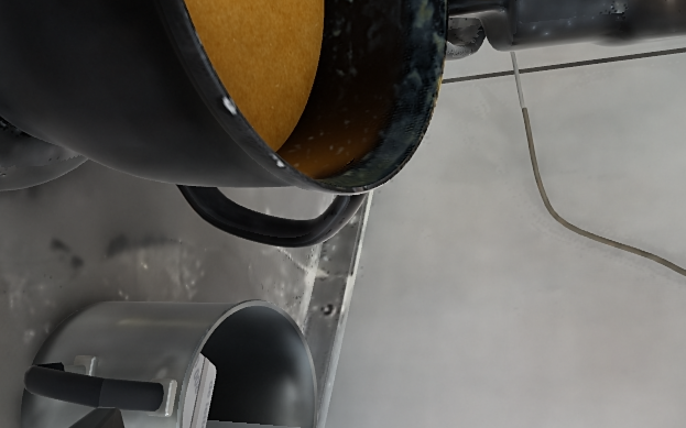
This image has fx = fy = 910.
Does the camera see pixel 483,72 at a greater distance than pixel 25,176? Answer: Yes
Does the camera see pixel 460,163 at a greater distance than pixel 186,182? Answer: Yes
Does the camera see pixel 393,207 at a greater distance than pixel 119,360? Answer: Yes
